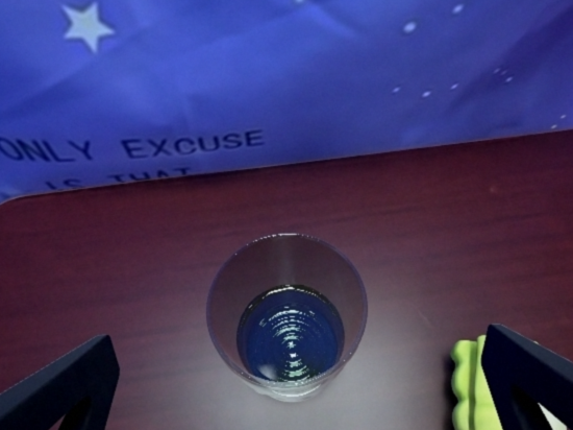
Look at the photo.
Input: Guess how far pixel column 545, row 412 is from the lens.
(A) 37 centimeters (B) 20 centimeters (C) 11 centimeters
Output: (B)
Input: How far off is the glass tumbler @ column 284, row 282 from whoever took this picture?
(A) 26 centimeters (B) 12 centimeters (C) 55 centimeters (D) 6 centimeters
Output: (A)
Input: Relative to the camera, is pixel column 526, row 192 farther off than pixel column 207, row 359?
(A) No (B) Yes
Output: (B)
